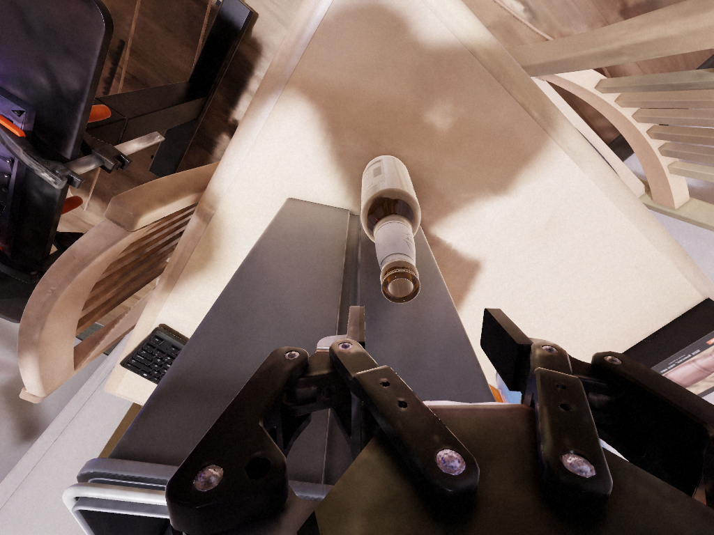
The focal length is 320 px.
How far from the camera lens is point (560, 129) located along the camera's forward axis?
1.232ft

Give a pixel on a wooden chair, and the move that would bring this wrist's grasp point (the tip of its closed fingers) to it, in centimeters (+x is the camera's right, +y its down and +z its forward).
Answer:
(79, 281), offset (-38.7, -1.0, 24.5)

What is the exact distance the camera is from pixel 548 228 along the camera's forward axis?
446 millimetres

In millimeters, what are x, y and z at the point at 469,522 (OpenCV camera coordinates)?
(21, 47, 60)

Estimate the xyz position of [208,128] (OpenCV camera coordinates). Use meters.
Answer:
(-0.510, -0.479, 1.115)

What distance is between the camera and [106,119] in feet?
2.056

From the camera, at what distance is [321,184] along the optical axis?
1.373 feet

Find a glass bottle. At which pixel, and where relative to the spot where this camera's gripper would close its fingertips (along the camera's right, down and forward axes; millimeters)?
(379, 216), offset (-13, -71, 115)

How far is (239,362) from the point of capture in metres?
0.196

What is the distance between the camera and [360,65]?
34.5 centimetres

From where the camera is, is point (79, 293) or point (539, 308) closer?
point (79, 293)

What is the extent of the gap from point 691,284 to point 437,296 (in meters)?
0.472

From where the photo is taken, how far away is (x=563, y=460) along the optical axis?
67mm

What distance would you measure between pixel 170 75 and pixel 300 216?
996 mm

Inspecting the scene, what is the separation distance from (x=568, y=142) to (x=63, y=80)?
60.5 centimetres

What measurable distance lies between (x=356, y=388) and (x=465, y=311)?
0.475 m

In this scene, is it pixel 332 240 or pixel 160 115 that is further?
pixel 160 115

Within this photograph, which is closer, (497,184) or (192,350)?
(192,350)

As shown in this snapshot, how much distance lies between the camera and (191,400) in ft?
0.557
